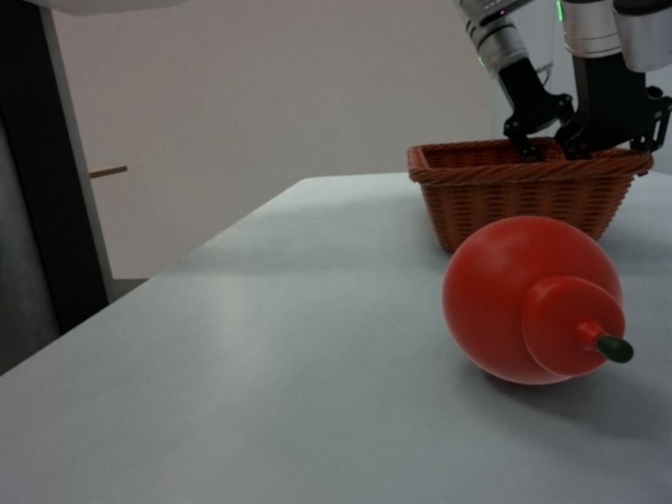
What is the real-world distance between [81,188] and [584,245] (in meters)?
0.550

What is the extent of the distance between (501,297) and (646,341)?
13.2 cm

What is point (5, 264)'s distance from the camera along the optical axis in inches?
17.20

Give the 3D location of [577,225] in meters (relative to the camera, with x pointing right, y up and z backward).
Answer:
(0.216, 0.024, -0.402)

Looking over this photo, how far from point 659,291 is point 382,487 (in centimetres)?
27.2

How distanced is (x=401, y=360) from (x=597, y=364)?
0.105 m

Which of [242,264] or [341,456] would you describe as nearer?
[341,456]

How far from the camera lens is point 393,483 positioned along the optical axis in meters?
0.175

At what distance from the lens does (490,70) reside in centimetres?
62.6

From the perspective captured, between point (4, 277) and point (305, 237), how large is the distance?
308 millimetres

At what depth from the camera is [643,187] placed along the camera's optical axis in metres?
0.695

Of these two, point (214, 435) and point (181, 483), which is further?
point (214, 435)

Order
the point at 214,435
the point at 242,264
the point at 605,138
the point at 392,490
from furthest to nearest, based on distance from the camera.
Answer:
the point at 242,264
the point at 605,138
the point at 214,435
the point at 392,490

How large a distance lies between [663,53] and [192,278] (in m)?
0.388

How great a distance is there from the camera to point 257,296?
0.374m

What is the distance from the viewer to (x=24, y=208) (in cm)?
45.5

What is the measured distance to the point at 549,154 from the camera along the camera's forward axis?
2.003ft

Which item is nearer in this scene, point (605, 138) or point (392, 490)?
point (392, 490)

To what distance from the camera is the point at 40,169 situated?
0.475m

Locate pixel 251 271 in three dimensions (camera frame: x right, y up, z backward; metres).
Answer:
(-0.082, -0.019, -0.438)

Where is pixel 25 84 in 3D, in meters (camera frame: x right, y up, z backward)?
(-0.317, 0.171, -0.461)

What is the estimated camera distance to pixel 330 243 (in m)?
0.513

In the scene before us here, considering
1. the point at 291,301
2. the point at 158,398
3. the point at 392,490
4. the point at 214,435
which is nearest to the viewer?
the point at 392,490
